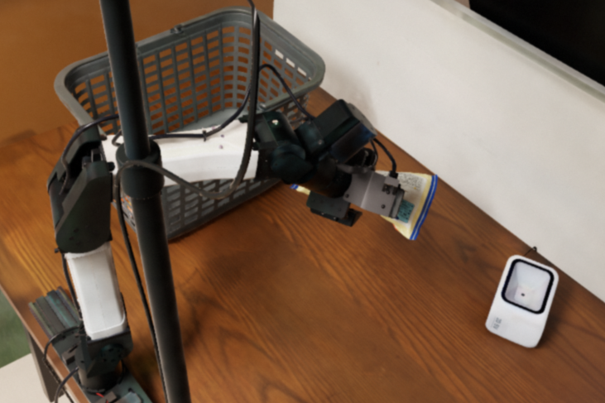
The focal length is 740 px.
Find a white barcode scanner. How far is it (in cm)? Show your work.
Location: (510, 317)
Edges: (509, 340), (536, 261)
Size in pixels = sqrt((536 - 509)^2 + (340 - 261)^2) = 83 px
Actual size ≈ 14.1 cm
Distance = focal length * actual size / size in pixels = 740 * 14.1 / 83 = 125.7 cm
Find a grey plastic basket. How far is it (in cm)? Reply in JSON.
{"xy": [174, 38], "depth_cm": 143.5}
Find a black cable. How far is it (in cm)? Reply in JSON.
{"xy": [254, 63], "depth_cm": 38.8}
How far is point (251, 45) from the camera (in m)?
1.519
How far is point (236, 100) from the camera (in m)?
1.604
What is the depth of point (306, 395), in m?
1.162
